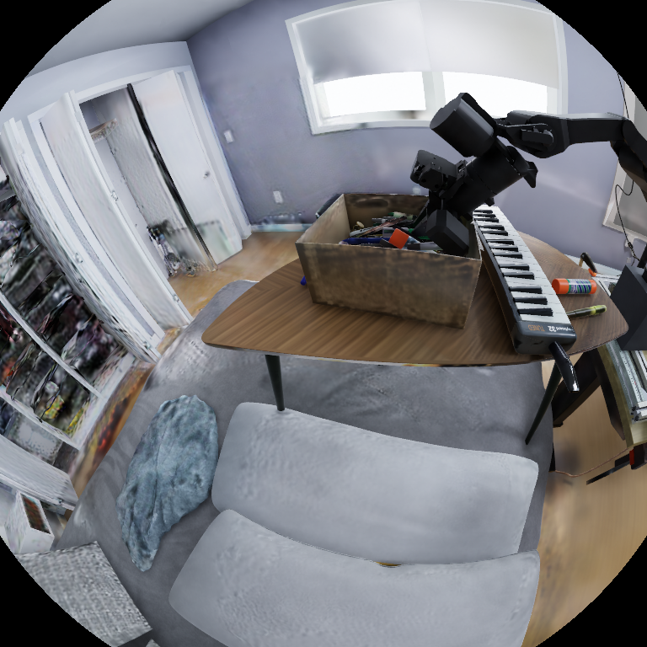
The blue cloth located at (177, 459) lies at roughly 720 mm from the camera.
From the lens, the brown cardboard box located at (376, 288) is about 341 mm away.
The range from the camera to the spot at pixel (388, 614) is 220 mm.
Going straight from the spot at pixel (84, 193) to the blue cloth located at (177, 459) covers 1716 mm.
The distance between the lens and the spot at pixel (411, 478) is 461 mm.
